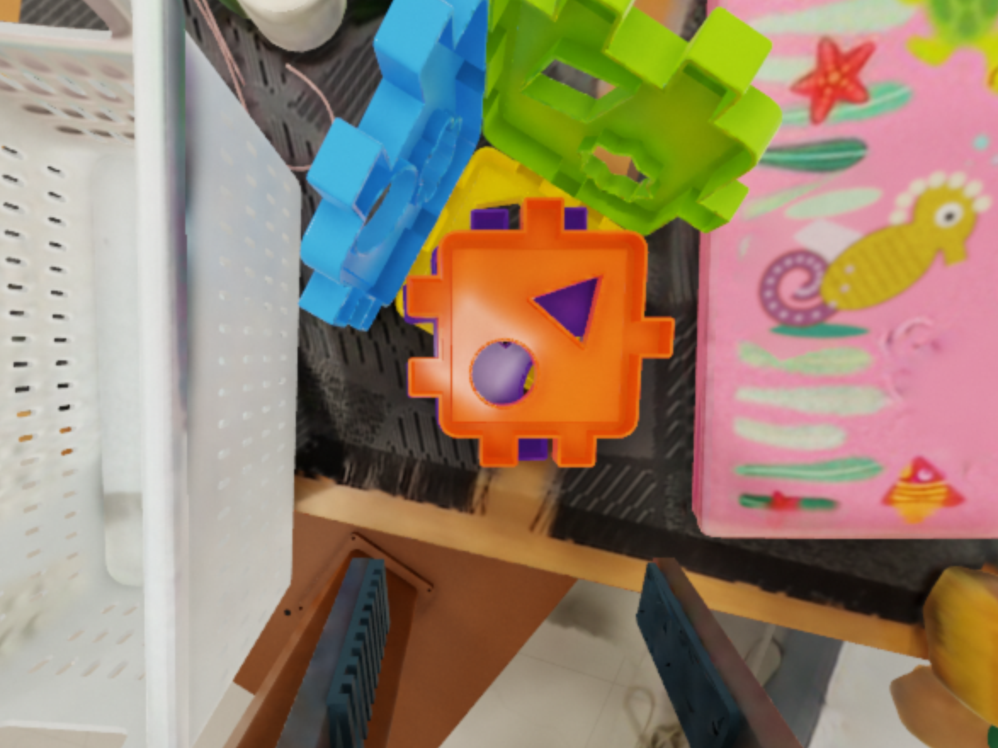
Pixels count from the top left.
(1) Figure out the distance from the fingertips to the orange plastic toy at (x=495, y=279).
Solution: approximately 0.140 meters
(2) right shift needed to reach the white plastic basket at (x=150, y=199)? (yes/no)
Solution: no
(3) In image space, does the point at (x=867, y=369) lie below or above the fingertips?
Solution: above
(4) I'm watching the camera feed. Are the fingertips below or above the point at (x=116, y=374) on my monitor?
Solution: below
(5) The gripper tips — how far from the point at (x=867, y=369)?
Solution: approximately 0.206 meters
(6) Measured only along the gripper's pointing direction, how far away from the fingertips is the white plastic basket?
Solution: approximately 0.030 meters
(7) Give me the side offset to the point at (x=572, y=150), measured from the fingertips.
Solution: right 0.035 meters
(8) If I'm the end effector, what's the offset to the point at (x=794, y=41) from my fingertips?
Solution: right 0.133 meters, up 0.175 meters, forward 0.146 meters
